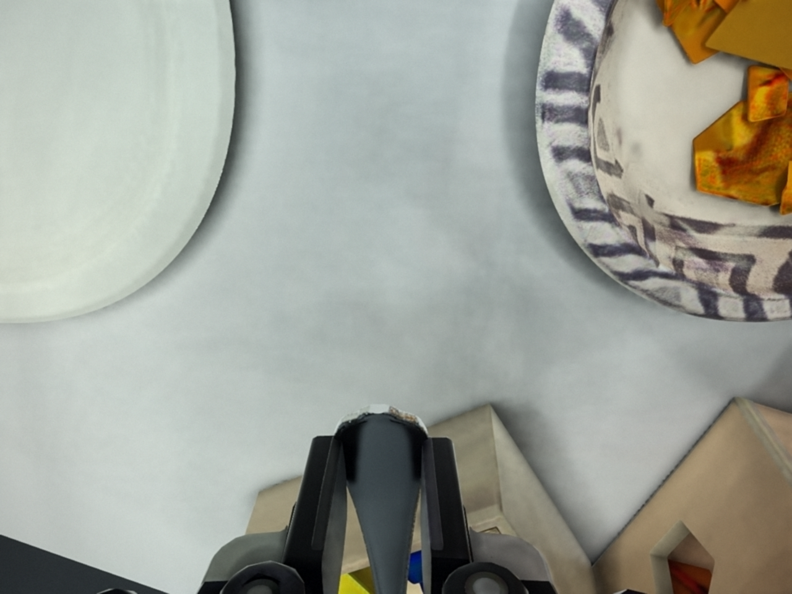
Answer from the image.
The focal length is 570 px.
Prompt: How much is the width of the corn chip at (x=771, y=105)? Measure in cm.
Response: 1.2cm.

Prompt: How long would a straight line from the corn chip at (x=771, y=105) to the spatula at (x=379, y=451) be? Measure in cm.
Response: 16.2cm.

Prompt: Which is at less depth: the spatula or the corn chip at (x=771, y=105)?
Response: The spatula.

